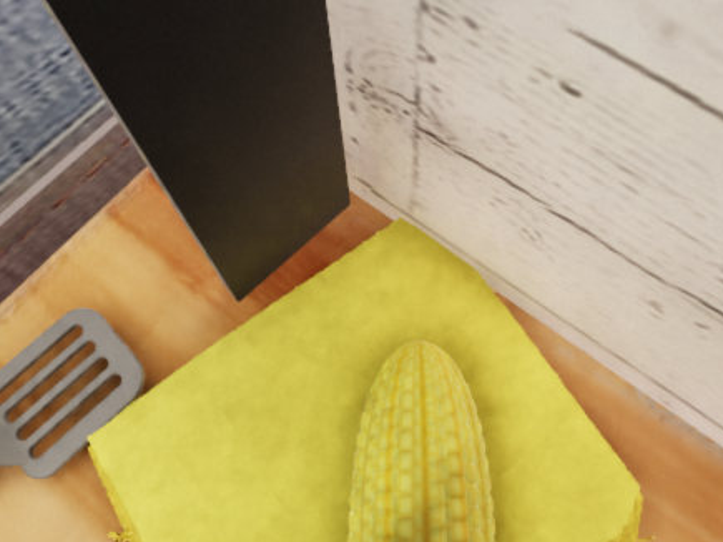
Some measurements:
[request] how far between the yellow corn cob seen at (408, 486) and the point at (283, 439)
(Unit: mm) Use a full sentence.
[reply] Taking depth into account, the yellow corn cob seen at (408, 486) and the point at (283, 439) are 44 mm apart.
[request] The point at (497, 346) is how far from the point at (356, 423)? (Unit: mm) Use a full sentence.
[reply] The direct distance between the point at (356, 423) and the point at (497, 346) works out to 43 mm.
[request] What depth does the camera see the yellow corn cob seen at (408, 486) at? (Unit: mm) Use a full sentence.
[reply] The estimated depth of the yellow corn cob seen at (408, 486) from the camera is 161 mm.
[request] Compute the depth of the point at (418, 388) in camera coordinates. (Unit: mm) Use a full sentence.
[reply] Along the camera's viewing axis, the point at (418, 388) is 173 mm out.
